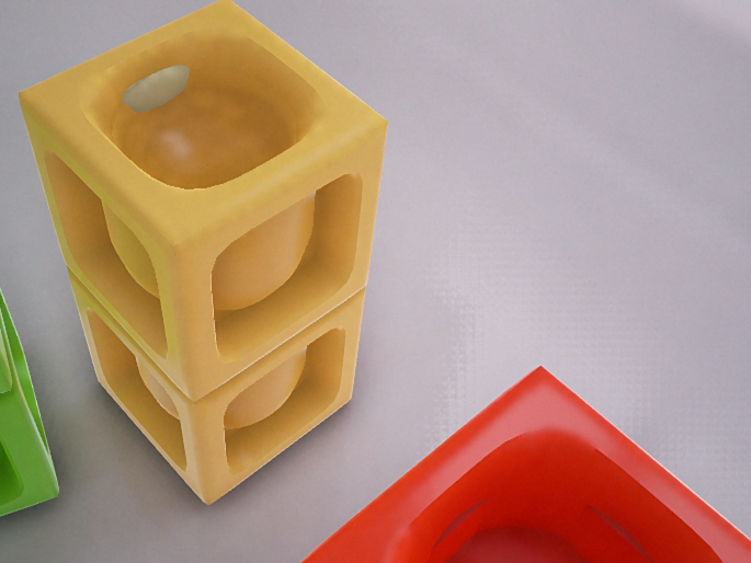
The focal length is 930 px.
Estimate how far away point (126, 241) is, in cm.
15.7
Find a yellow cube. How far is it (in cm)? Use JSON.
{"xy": [197, 219], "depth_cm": 13.5}
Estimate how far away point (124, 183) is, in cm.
13.9
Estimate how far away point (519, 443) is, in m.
0.12
